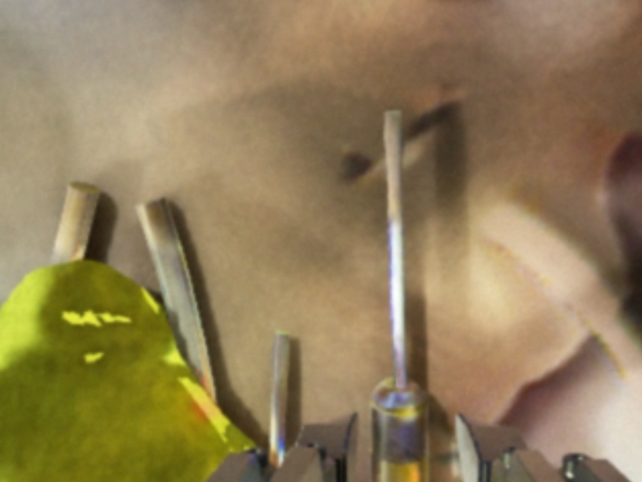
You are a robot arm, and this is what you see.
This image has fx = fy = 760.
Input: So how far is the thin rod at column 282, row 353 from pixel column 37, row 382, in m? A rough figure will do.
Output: 0.07 m
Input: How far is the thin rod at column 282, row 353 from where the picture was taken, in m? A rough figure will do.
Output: 0.24 m
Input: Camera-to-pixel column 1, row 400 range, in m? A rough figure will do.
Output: 0.23 m
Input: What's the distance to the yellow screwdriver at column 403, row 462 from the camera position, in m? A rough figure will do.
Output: 0.23 m
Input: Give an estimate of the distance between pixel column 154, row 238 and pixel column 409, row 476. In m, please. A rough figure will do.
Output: 0.11 m
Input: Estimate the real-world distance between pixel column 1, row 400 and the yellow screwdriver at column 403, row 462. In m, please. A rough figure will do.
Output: 0.12 m
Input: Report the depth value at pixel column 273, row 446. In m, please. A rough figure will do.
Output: 0.25 m
